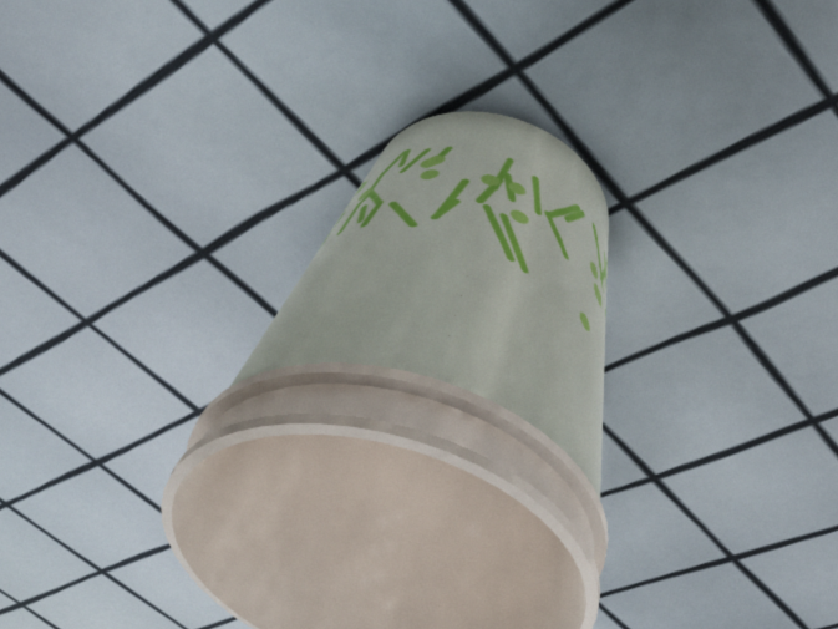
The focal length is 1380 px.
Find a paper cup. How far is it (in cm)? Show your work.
Position in the image: (391, 355)
Edges: (285, 301), (607, 523)
Size in the image = √((607 - 285)² + (523 - 301)²) = 391 px
Real size ≈ 6.6 cm
Distance from the camera = focal length × real size / size in the image = 1380 × 6.6 / 391 = 23.3 cm
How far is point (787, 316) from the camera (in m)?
0.293
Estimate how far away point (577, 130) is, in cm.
26.7
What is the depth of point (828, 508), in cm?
33.9
